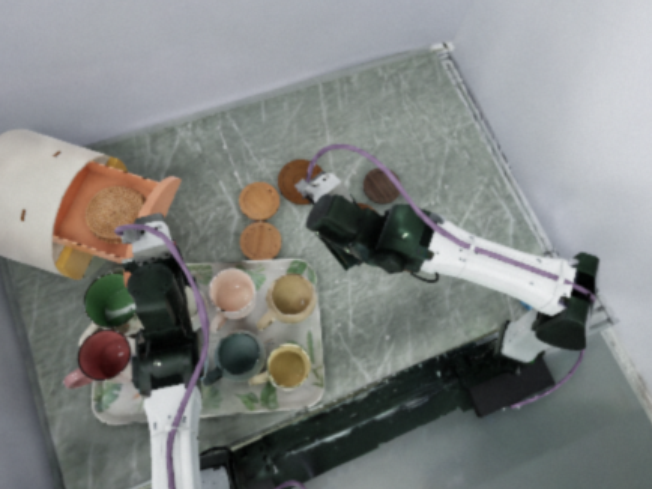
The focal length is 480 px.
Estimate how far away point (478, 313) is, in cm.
106.6
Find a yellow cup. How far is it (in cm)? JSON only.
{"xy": [283, 360], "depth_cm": 98.0}
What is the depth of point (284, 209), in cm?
109.0
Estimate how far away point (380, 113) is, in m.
1.190
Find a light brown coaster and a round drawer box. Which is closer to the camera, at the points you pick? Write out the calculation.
Light brown coaster: pixel (256, 203), depth ≈ 108.0 cm
Round drawer box: pixel (42, 211), depth ≈ 78.3 cm
Depths: 78.3 < 108.0
Answer: round drawer box
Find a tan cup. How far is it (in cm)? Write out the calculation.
Position in the image: (298, 292)
Edges: (266, 297), (312, 313)
Size in the image = √((312 − 266)² + (313 − 297)²) = 49 px
Actual size ≈ 9.6 cm
Depth = focal length × actual size ÷ size in the image = 480 × 9.6 ÷ 49 = 94.0 cm
